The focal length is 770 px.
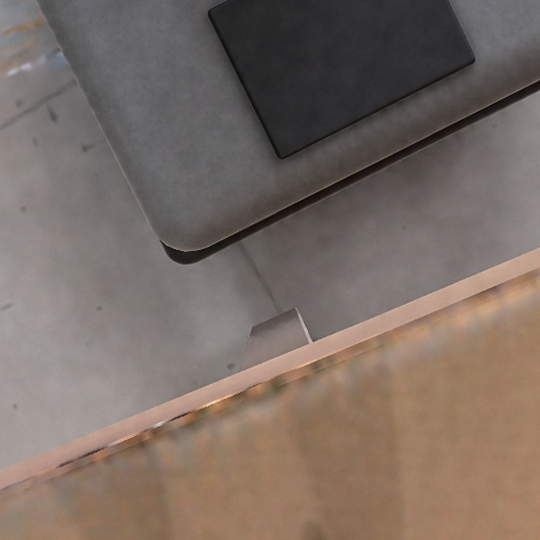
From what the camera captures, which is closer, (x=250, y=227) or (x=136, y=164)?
(x=136, y=164)

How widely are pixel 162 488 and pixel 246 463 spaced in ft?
0.033

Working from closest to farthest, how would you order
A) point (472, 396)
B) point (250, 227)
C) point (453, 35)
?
point (472, 396), point (453, 35), point (250, 227)

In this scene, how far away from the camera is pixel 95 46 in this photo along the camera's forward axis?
2.336 ft

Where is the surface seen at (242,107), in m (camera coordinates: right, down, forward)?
(-0.025, -0.148, 0.713)

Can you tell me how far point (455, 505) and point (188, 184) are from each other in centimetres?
64.4

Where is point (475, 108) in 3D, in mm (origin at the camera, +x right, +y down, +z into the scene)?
(195, -152, 739)

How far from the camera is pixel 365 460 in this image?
3.40 inches

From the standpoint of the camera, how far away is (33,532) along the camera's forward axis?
0.284 feet

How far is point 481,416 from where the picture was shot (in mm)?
86

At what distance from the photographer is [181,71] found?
0.712 m

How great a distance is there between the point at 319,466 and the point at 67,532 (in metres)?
0.030

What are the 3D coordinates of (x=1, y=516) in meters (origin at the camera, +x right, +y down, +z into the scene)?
(-0.031, 0.028, 0.087)

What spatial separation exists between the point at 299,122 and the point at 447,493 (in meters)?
0.640

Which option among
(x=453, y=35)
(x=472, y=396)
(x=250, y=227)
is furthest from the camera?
(x=250, y=227)

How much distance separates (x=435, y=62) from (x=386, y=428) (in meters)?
0.665

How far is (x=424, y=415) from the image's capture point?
86 millimetres

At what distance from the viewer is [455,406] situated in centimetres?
8.6

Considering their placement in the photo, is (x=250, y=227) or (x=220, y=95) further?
(x=250, y=227)

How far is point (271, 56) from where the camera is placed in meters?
0.705

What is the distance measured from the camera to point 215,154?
714 mm

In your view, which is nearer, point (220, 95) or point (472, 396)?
point (472, 396)
